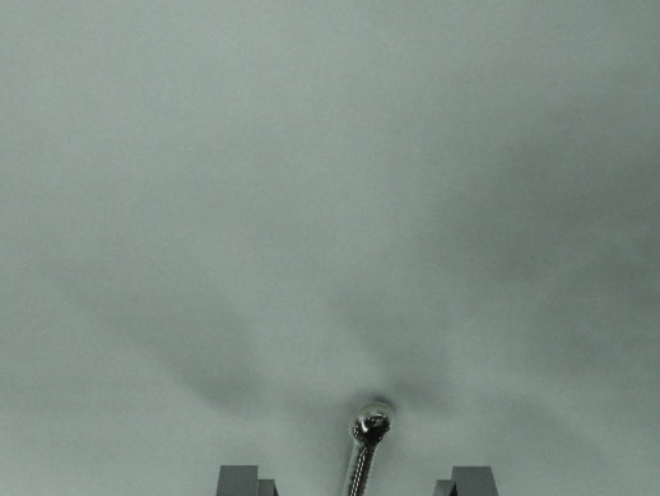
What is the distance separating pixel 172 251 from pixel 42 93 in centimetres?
2.4

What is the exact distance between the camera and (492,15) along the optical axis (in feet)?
0.314

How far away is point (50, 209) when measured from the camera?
0.109 meters

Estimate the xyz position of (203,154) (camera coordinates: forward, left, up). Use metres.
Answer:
(0.105, 0.014, 0.010)

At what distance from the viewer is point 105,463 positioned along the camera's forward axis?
140 millimetres

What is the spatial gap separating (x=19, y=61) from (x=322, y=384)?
57 millimetres

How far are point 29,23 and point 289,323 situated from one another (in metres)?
0.048

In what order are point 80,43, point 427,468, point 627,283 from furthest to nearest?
1. point 427,468
2. point 627,283
3. point 80,43

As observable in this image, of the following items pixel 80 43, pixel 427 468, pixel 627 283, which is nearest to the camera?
pixel 80 43

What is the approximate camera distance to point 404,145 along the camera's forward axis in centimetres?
10.5

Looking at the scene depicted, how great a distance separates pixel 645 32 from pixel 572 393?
53mm

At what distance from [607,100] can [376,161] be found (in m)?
0.025

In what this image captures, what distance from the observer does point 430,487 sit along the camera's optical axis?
0.475 ft

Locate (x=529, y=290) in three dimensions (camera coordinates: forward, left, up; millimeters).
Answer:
(119, -24, -5)

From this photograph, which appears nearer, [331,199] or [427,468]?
[331,199]

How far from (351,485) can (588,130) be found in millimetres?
62

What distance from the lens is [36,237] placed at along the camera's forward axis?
112 mm

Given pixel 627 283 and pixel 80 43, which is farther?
pixel 627 283

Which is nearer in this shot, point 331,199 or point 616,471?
point 331,199

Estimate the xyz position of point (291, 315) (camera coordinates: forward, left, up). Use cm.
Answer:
(12.1, 0.5, -0.8)

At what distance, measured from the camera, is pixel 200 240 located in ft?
0.370

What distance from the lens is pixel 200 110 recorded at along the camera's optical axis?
10.2 cm

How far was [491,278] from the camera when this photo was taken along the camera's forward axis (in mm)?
118
